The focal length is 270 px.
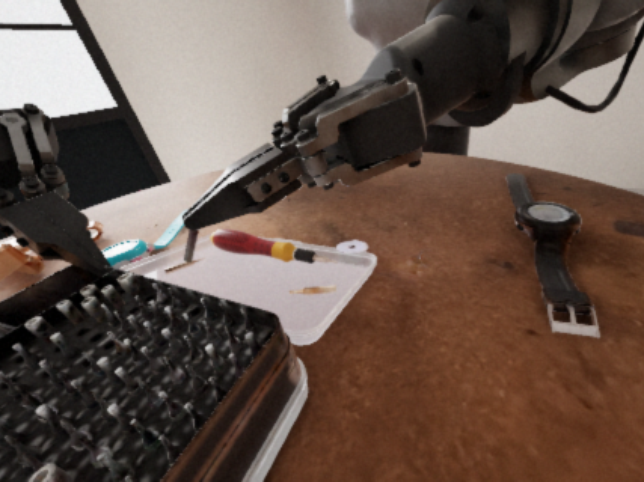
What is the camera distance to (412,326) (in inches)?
5.92

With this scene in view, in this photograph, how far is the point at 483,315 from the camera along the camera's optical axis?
14.6 cm

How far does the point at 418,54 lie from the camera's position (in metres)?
0.13

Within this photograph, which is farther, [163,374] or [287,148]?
[287,148]

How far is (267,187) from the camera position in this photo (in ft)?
0.45

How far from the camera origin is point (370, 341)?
0.486 feet

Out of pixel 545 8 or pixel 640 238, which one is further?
pixel 640 238

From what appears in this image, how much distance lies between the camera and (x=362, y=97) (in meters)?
0.11

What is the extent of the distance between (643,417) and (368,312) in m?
0.12

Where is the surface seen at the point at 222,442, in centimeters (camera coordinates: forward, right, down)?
(8.5, -3.0, 6.1)

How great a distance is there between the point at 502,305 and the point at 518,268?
1.49 inches

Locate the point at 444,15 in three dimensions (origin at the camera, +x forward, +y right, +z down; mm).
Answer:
(142, 66, -122)

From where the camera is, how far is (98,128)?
162.2 cm

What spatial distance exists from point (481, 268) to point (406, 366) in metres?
0.09

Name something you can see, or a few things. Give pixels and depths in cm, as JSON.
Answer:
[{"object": "black watch", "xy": [554, 238], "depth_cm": 16.9}]

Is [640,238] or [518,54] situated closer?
[518,54]

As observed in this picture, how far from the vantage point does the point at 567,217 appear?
17.3 centimetres

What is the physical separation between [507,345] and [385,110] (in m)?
0.13
